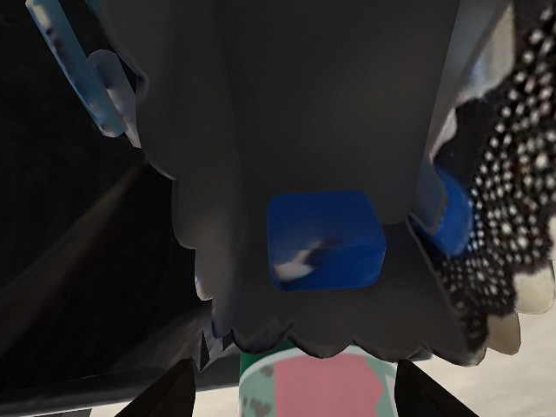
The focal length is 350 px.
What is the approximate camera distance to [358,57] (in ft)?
0.43

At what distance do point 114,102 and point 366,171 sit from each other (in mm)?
280

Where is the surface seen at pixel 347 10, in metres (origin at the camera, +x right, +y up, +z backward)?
(0.024, 0.069, -0.121)

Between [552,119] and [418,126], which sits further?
[418,126]

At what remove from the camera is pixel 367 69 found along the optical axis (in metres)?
0.14

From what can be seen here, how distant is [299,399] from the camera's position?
0.15 m

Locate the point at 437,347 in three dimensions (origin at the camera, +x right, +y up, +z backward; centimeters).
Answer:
(7.0, -6.1, -15.2)

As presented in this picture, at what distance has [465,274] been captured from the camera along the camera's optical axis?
0.15 meters

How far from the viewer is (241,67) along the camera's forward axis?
0.13 meters

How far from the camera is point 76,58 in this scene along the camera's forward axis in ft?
1.04

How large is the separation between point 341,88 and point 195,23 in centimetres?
6.2

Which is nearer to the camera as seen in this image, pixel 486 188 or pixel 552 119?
pixel 552 119

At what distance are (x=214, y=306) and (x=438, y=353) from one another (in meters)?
0.10

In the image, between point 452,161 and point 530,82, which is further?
point 452,161

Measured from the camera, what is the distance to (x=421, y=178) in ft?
0.55

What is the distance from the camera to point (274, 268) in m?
0.15

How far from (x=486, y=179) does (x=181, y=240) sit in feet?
0.36
